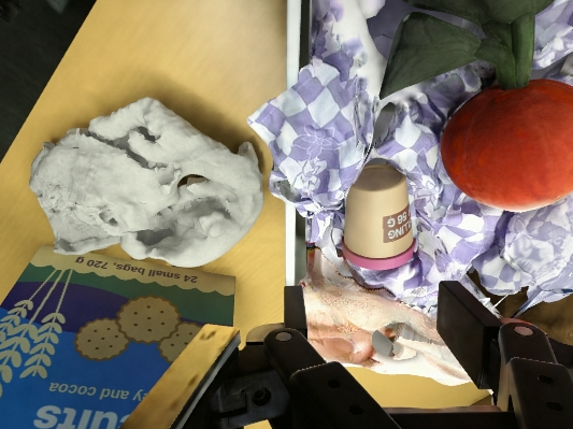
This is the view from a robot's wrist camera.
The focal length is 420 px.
Input: Tell me if the beige container at column 387, row 223 is wider than 2.3 cm. (Y/N)
Output: Y
Input: What's the minimum gripper opening that fits around the crumpled grey-white mass (centimetres)?
Output: about 15.4 cm
Input: Along its longest axis, how long is the crumpled grey-white mass (centimetres)?
Output: about 21.7 cm
Input: How much length does the beige container at column 387, row 223 have (centimetres)?
Output: about 6.3 cm
Input: Which one is more distant from the lens: the beige container at column 387, row 223 or the crumpled grey-white mass?
Output: the crumpled grey-white mass
